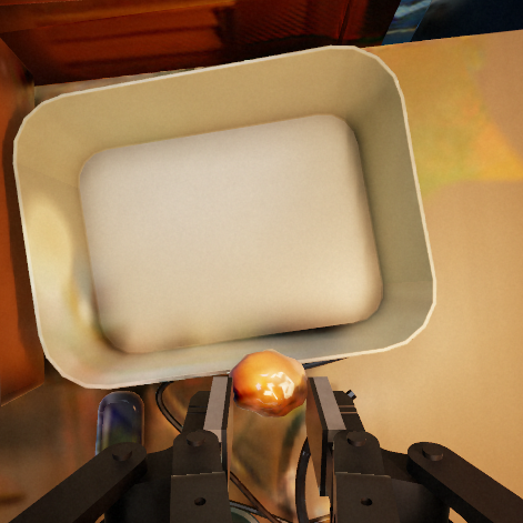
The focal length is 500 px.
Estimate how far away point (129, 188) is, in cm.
26.3
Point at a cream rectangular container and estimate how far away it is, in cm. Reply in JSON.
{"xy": [223, 213], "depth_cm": 26.1}
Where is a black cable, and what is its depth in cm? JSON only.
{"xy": [300, 503], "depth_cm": 23.8}
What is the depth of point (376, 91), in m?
0.219
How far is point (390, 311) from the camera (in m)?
0.240
